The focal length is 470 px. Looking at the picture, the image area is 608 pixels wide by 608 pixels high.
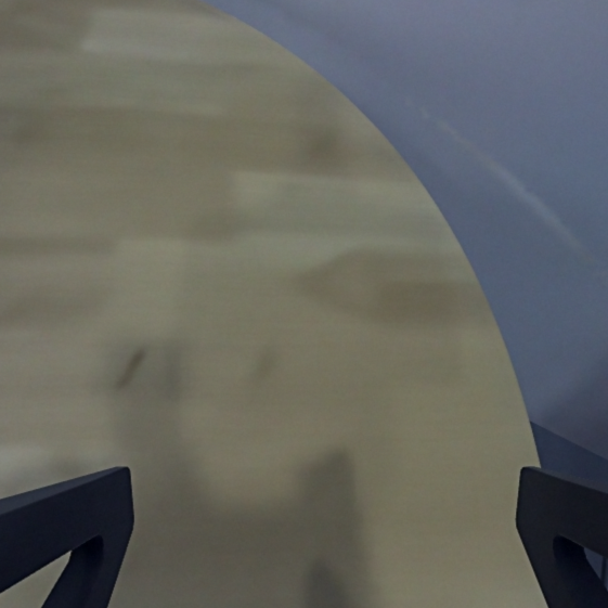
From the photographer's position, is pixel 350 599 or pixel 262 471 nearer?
pixel 350 599

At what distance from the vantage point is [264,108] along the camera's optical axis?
1.011 feet

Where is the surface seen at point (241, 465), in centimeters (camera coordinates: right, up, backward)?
(-2.6, -6.6, -19.3)

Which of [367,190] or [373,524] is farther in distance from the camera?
[367,190]

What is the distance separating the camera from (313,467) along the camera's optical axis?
19.5 cm

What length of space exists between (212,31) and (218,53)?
2.6 cm

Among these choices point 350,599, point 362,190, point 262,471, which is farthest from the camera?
point 362,190

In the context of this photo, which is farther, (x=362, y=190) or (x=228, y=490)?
(x=362, y=190)

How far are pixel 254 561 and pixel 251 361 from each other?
8.2 cm

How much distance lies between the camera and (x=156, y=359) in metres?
0.213

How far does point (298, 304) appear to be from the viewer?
23.5 centimetres

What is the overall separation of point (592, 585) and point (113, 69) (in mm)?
354

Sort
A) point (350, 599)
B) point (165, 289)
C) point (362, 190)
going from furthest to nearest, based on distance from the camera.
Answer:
point (362, 190) → point (165, 289) → point (350, 599)

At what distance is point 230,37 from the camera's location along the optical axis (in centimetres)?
34.4

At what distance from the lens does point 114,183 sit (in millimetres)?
263

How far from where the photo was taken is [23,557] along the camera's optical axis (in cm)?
6.3

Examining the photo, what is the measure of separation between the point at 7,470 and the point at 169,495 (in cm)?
6.4

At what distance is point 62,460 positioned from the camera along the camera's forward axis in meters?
0.188

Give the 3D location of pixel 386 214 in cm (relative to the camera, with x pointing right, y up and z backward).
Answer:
(4.7, 5.2, -27.2)

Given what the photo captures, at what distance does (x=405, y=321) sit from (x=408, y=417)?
50 millimetres

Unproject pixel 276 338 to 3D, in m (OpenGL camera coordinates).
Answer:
(-0.013, -0.017, -0.224)

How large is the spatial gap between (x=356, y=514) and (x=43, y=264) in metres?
0.186

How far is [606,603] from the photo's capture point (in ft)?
0.255
